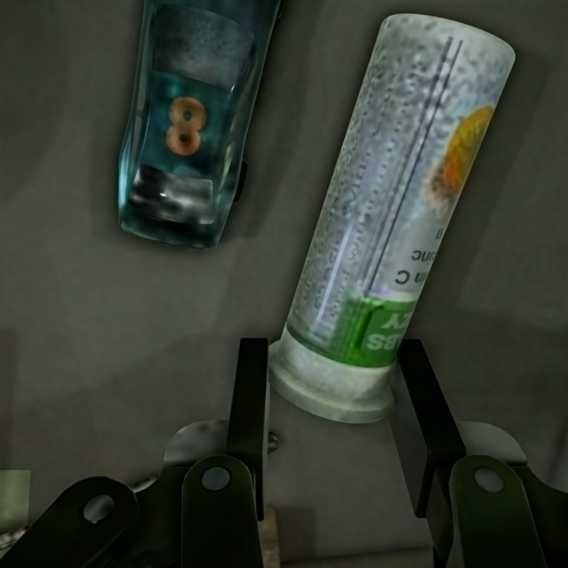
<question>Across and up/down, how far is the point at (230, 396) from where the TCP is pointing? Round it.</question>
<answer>Just 3 cm to the left and 2 cm down.</answer>
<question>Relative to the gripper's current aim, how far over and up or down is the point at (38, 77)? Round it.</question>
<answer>It needs 7 cm to the left and 7 cm up.</answer>
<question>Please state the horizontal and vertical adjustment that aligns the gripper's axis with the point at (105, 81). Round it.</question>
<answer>5 cm to the left and 7 cm up, then it's aligned.</answer>
